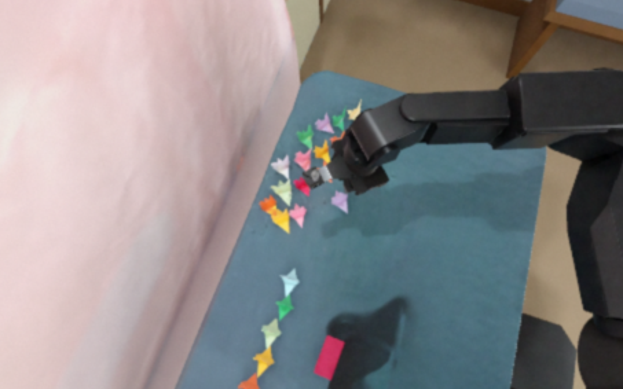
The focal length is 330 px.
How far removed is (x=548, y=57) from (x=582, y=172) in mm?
1588

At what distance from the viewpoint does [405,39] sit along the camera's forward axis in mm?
1706

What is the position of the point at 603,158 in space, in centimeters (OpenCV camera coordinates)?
(43.2, -5.3, 43.9)

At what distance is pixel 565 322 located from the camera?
4.122ft

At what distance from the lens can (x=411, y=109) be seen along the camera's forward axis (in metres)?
0.439

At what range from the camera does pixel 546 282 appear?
1.306 m

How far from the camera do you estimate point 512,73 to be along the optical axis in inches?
61.39

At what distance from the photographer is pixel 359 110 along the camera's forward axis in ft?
2.497

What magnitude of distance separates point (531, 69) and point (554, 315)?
121.8 centimetres

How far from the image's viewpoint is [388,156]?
46.4 centimetres

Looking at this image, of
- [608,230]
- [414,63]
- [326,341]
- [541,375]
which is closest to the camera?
[608,230]

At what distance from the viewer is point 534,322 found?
1.052m

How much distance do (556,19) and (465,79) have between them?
0.446m

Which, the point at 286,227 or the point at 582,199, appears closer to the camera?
the point at 582,199

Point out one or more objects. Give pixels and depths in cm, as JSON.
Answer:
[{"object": "red folded paper", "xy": [333, 344], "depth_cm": 62.5}]

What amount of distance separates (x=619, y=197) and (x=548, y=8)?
1.245m

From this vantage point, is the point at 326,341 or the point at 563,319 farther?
the point at 563,319

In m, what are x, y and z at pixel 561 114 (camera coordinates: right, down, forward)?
(0.330, -0.105, 0.396)
